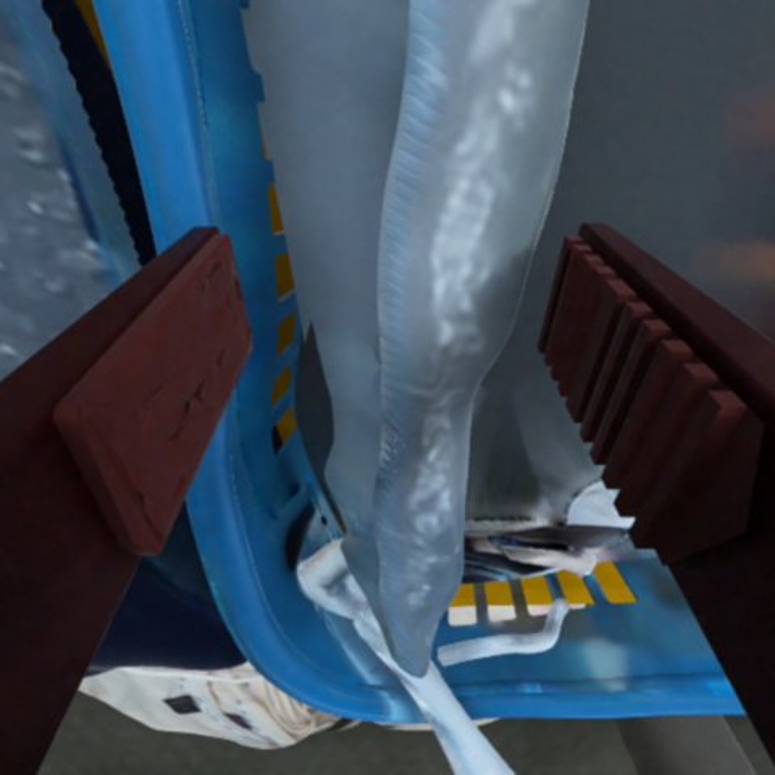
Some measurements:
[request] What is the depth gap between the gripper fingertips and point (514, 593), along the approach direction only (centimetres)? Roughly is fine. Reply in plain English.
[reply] Around 2 cm to go.
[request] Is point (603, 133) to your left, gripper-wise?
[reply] No
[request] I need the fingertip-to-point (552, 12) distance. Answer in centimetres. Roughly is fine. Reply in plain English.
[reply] About 4 cm from point (552, 12).
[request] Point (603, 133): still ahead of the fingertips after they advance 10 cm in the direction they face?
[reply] No
